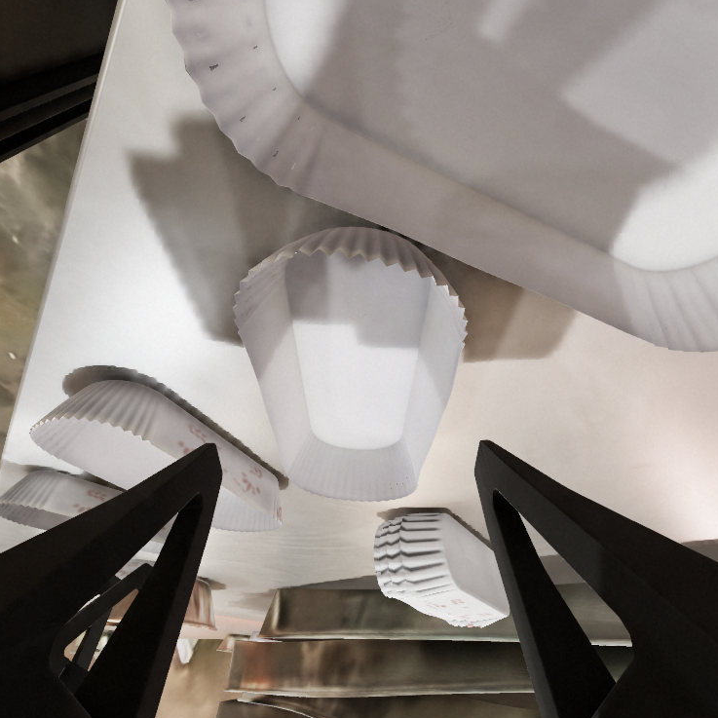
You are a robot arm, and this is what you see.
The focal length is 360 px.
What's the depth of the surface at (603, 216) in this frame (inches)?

3.8 inches

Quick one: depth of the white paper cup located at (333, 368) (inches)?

6.0 inches

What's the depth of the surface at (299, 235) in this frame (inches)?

4.2 inches

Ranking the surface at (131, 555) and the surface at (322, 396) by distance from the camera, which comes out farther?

The surface at (322, 396)

